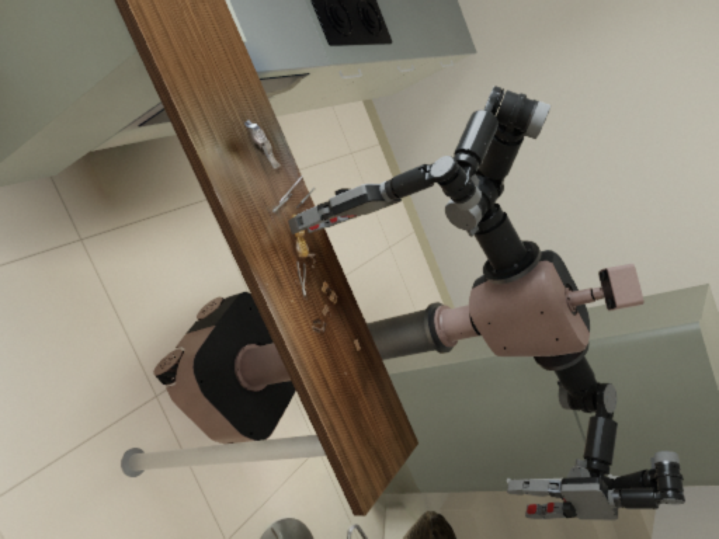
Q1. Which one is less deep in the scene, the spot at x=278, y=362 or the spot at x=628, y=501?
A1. the spot at x=628, y=501

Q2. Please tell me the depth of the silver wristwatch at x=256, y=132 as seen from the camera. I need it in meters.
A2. ~1.45m

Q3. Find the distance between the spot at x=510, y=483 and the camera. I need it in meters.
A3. ~1.73m

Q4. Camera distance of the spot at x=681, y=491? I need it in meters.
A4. ~1.52m

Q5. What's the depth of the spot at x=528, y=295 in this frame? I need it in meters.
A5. ~1.58m

